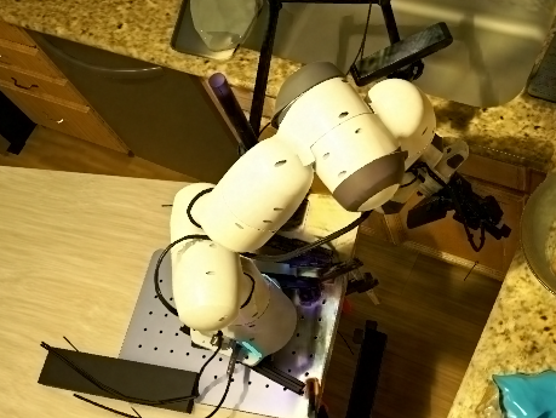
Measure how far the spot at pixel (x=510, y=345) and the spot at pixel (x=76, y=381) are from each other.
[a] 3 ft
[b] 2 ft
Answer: [a] 3 ft
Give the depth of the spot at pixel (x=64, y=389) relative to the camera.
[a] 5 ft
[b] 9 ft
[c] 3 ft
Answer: [a] 5 ft
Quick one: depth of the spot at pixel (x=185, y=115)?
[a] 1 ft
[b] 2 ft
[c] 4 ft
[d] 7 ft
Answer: [d] 7 ft
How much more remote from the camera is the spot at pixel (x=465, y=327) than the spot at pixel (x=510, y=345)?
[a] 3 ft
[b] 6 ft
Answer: [a] 3 ft
